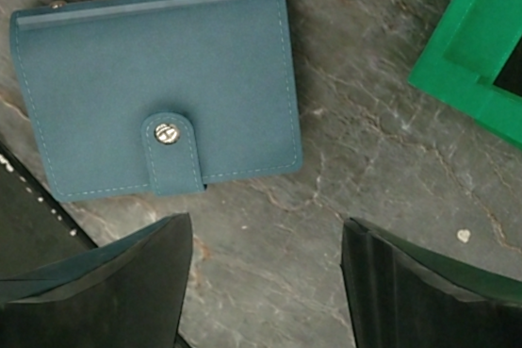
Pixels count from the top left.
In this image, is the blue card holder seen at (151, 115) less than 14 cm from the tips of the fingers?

yes

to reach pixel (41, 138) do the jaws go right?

no

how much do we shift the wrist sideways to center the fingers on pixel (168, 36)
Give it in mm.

Roughly 37 mm left for pixel (168, 36).

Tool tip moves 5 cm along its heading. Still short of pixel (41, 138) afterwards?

yes

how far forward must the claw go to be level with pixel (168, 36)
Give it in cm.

Looks like 7.9 cm.

